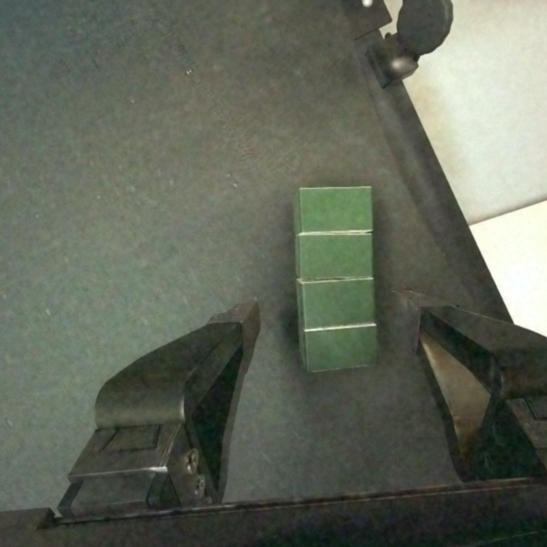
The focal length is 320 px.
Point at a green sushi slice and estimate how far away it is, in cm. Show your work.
Pixel: (324, 259)
Edges: (295, 256), (372, 255)
Span in the image = sqrt((372 - 295)^2 + (256 - 255)^2) = 77 px
Actual span: about 3.8 cm
Depth = focal length * actual span / span in the image = 320 * 3.8 / 77 = 15.8 cm
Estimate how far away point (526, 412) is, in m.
0.072
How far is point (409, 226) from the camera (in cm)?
19.3
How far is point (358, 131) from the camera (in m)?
0.185
